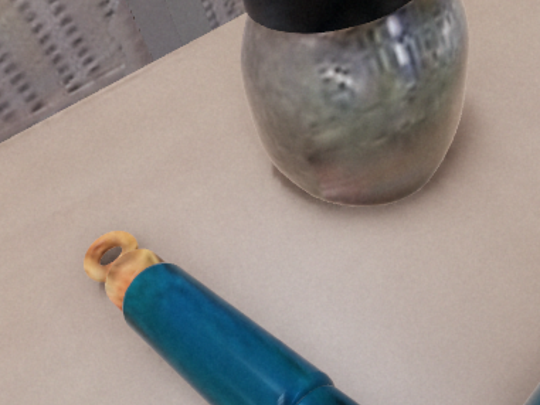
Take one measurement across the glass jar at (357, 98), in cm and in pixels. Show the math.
Actual size ~ 7.8 cm
Endpoints: (253, 126), (467, 70)
Size in the image = sqrt((467 - 253)**2 + (126 - 70)**2) = 221 px
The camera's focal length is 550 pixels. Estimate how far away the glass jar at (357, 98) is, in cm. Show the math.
Distance = focal length * actual size / size in the image = 550 * 7.8 / 221 = 19.4 cm
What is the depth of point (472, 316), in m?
0.186
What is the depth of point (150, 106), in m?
0.321
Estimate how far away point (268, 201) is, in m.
0.247
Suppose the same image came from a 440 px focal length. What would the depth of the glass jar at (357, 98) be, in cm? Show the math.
Distance = focal length * actual size / size in the image = 440 * 7.8 / 221 = 15.5 cm
